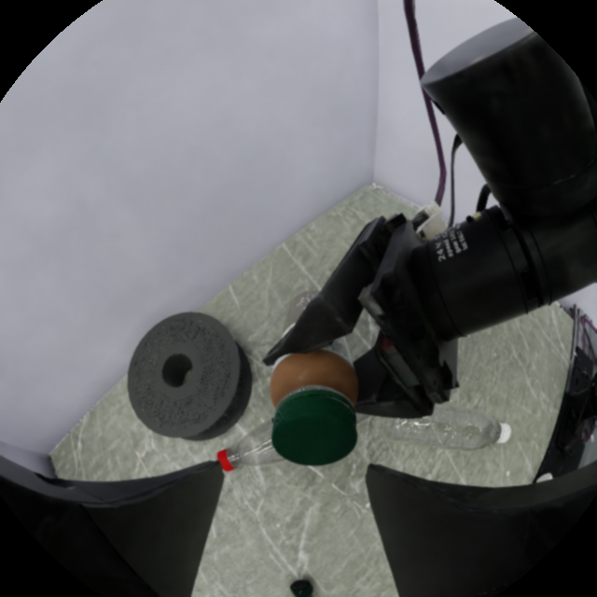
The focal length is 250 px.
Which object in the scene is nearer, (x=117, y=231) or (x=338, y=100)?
(x=117, y=231)

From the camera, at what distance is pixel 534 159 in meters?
0.038

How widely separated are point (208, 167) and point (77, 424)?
577mm

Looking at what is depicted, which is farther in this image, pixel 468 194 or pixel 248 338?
pixel 468 194

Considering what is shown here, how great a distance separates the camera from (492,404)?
0.293m

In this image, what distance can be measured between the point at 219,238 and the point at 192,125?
0.686 ft

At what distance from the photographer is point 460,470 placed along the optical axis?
0.813 ft

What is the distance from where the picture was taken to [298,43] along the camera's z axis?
257 millimetres

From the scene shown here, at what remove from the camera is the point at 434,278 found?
10.0 cm

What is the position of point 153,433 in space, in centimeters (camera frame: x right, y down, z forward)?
(-24.7, 22.9, 32.4)

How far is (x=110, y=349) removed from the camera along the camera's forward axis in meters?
0.353

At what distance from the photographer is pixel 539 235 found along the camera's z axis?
0.061m

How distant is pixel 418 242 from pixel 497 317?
6.9cm

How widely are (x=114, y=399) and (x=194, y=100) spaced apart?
0.532 metres

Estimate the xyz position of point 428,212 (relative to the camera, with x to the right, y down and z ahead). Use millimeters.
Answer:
(112, -75, 183)

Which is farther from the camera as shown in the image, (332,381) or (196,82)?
(196,82)

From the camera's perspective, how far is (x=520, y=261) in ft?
0.227
